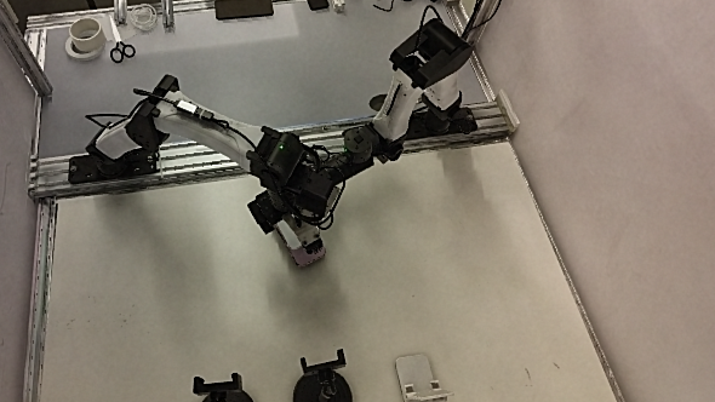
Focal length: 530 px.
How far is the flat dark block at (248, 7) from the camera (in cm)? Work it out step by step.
Physical size ≈ 16.8 cm
Edges: (214, 10), (272, 5)
Size in the image = sqrt((272 - 214)^2 + (10 - 5)^2) = 58 px
Distance = focal length * physical size / size in the image = 530 * 16.8 / 58 = 153.5 cm
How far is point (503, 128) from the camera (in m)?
1.329
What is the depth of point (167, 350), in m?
1.052
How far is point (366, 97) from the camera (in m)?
1.379
